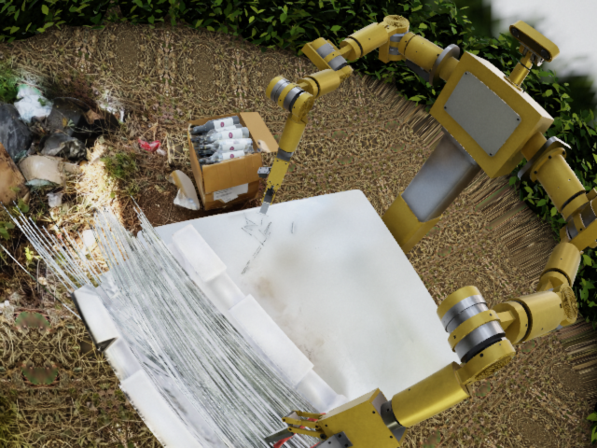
Input: Depth of the surface at (437, 176) from the viewer?
A: 2.134 metres
B: 1.407 metres
C: 0.611 metres
D: 0.927 metres
Output: D
Input: If you measured from the camera, how much farther would the curved flattened debris @ (187, 201) be than the surface at (145, 249)?
A: 1.125 metres
B: 0.784 metres
Output: A
Input: Depth reading at the surface at (499, 161)?
A: 0.695 metres
B: 1.125 metres
C: 0.430 metres
Output: A
Input: What is the distance between the camera and the surface at (379, 428)?
A: 0.305 metres
B: 0.160 metres
Output: A
Input: Less than 0.8 metres between the lens and the surface at (281, 447)?
A: Yes
B: No
Output: A
Input: How much distance lies between the curved flattened debris @ (187, 201) and the surface at (379, 428), point to point?
A: 0.901 metres
B: 1.661 metres
C: 3.062 metres
Output: B
Input: Not the pixel distance, the real one: how far is the surface at (145, 249) from the surface at (437, 176)?
A: 0.139 metres
B: 0.260 metres
C: 0.906 metres
D: 0.485 metres
Output: C
Input: Given the surface at (488, 319) and the surface at (148, 410), return the one closer to the camera.
A: the surface at (148, 410)
B: the surface at (488, 319)
Output: B
